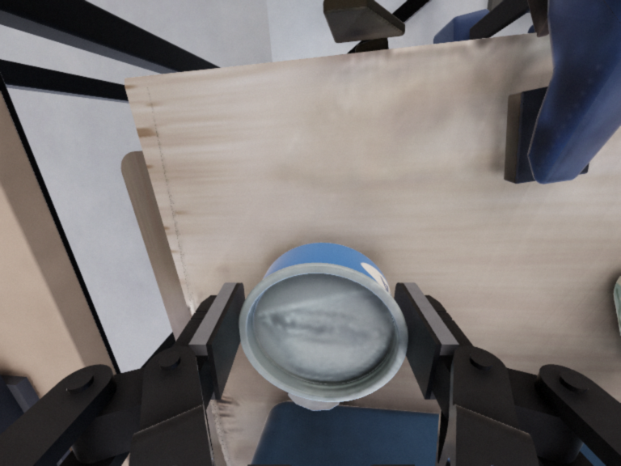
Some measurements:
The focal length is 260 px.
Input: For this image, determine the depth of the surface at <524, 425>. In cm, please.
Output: Roughly 6 centimeters.
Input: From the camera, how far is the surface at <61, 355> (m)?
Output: It's about 0.21 meters away.
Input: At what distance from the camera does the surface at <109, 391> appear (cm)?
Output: Roughly 6 centimeters.
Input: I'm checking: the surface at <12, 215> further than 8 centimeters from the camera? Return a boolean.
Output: True
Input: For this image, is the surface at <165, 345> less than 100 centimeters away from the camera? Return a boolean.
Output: True
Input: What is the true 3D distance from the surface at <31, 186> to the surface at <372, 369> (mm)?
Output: 243 millimeters
